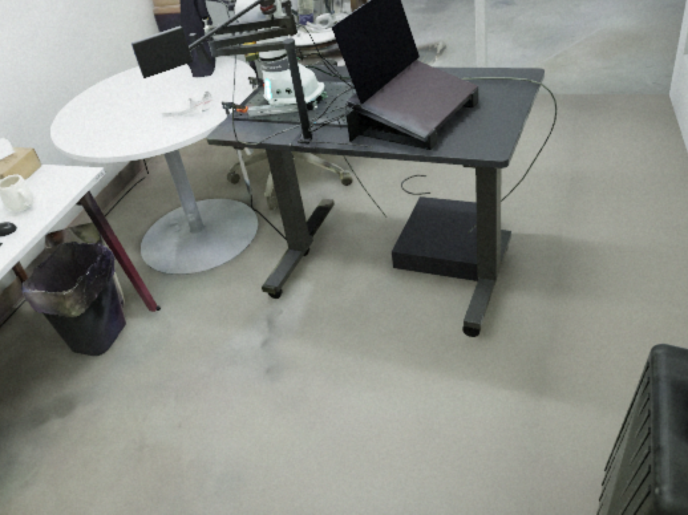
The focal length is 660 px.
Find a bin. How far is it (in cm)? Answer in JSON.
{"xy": [77, 303], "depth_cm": 252.1}
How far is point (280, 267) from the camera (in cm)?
281.5
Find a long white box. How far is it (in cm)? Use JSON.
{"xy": [5, 147], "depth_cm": 250.9}
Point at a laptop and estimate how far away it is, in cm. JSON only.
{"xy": [430, 89], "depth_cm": 211.7}
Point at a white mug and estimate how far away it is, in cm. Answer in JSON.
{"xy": [12, 185], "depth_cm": 224.8}
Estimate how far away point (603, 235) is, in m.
2.72
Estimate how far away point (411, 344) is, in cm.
246.6
